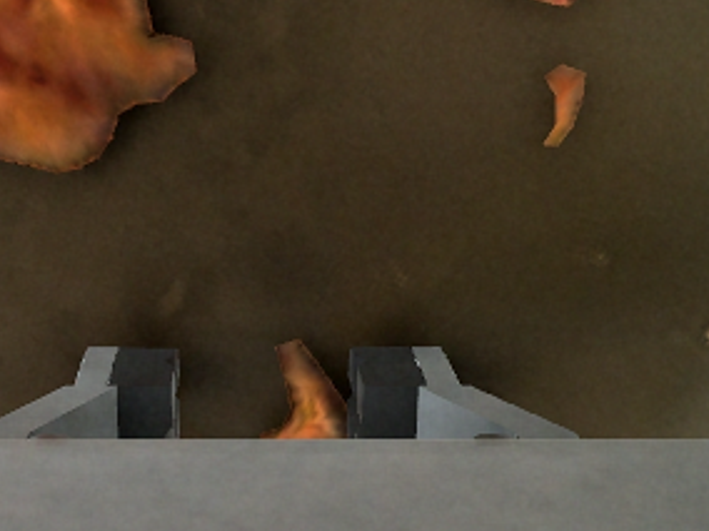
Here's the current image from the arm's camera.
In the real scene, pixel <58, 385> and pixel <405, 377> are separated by 6 cm, point to point.
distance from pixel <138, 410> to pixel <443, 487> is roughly 6 cm
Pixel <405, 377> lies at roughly 15 cm from the camera.
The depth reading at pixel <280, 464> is 11 cm.
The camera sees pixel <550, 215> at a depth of 16 cm.
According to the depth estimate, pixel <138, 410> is 15 cm from the camera.
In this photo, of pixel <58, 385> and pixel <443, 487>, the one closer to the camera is pixel <443, 487>.
